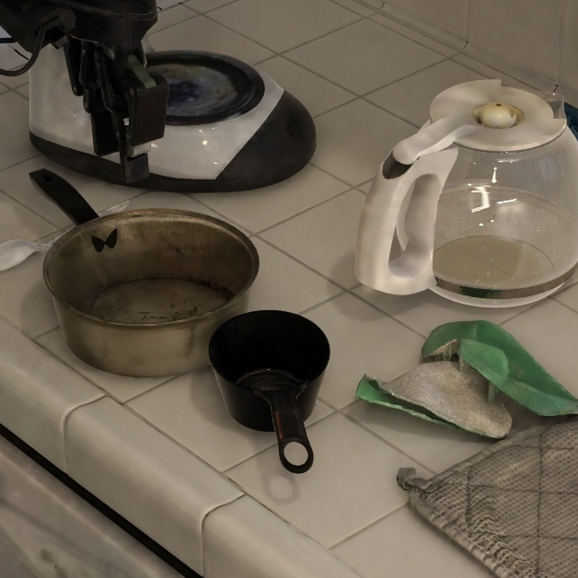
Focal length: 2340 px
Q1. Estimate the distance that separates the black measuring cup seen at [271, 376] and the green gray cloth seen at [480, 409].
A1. 0.16m

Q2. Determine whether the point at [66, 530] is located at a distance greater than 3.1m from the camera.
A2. No

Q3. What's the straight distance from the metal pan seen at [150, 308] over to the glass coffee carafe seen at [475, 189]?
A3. 0.27m

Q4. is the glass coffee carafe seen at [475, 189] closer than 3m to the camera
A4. Yes

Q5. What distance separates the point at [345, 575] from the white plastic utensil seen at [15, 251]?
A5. 0.46m

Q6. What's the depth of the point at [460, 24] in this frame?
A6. 2.17m

